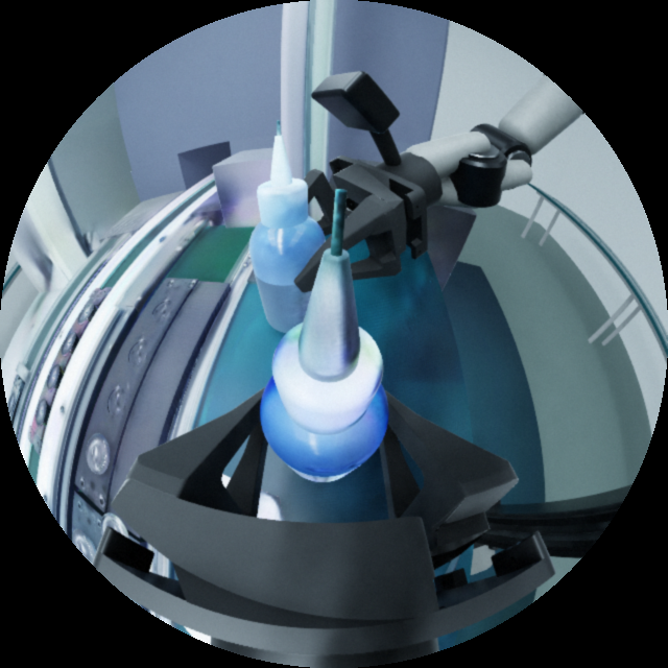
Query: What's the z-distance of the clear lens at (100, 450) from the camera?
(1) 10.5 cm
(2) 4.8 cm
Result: (1)
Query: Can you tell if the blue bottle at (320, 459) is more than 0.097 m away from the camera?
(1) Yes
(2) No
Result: (2)
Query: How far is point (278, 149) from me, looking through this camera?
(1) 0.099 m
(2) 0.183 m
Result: (1)
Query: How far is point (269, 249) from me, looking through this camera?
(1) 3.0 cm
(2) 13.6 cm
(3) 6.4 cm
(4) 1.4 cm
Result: (2)
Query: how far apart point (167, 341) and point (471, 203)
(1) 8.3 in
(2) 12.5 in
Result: (2)
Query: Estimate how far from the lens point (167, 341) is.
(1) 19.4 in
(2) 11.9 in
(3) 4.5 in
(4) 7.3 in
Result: (4)
